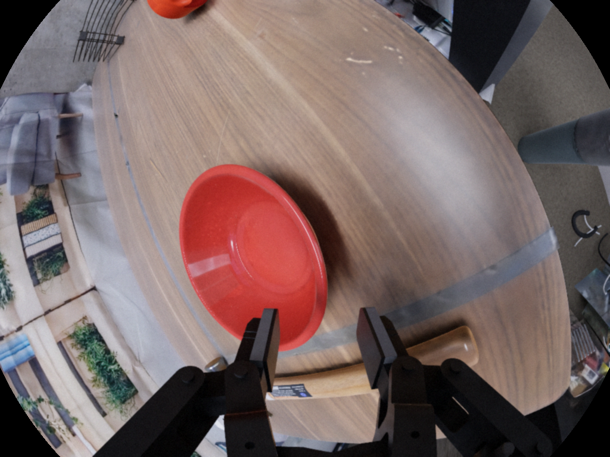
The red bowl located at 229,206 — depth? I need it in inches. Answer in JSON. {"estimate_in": 8.7}
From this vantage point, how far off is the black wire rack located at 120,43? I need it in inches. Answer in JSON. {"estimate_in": 13.5}
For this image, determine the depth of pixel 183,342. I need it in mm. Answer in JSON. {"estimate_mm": 432}
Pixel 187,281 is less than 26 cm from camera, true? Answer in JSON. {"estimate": false}
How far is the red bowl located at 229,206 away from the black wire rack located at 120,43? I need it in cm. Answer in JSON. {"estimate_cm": 67.7}
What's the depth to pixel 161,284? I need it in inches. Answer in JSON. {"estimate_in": 16.0}
